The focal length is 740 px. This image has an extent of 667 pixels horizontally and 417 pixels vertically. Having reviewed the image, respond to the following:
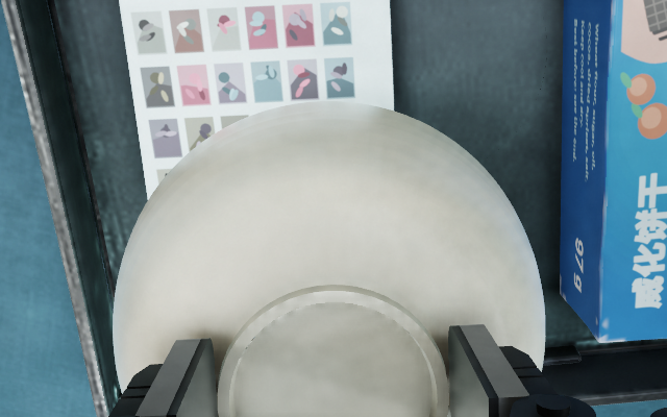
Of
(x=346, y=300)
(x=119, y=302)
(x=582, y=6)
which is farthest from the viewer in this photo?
(x=582, y=6)

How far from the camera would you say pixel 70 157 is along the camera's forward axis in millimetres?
277

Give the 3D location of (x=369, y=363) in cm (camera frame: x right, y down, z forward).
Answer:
(0.7, 3.2, 15.4)

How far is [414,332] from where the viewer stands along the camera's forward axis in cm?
15.0

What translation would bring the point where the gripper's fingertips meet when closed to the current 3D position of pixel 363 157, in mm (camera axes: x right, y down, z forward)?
(7, -47, 14)

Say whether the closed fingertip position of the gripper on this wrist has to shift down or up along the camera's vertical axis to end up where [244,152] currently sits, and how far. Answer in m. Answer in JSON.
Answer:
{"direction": "up", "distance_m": 0.049}

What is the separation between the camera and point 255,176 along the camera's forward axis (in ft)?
0.535

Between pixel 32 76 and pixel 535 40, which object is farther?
pixel 535 40

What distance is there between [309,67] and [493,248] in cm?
12.6

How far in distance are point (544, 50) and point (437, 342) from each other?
0.548 feet

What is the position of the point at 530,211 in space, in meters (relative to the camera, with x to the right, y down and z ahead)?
(0.082, 0.001, 0.305)

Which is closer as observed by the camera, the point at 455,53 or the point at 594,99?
the point at 594,99

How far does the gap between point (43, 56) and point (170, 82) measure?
44 millimetres

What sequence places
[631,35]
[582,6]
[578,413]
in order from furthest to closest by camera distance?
[582,6]
[631,35]
[578,413]

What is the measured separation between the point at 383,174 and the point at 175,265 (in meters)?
0.049

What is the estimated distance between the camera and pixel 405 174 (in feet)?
0.538

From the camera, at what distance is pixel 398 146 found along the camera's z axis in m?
0.172

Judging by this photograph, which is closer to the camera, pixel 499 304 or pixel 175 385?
pixel 175 385

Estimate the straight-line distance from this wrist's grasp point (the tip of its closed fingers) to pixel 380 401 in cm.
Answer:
1.2

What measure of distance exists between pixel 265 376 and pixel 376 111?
0.251 feet

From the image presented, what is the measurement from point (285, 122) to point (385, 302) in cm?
5.6

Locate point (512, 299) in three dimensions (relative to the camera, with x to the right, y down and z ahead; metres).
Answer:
(0.040, 0.020, 0.165)

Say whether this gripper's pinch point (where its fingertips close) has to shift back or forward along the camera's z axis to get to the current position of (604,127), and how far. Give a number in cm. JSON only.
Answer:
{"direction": "forward", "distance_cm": 9.5}

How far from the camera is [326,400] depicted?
0.155m

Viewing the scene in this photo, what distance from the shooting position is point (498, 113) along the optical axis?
0.954 ft

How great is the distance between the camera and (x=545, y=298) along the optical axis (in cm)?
31.9

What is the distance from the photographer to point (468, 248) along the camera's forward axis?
160 mm
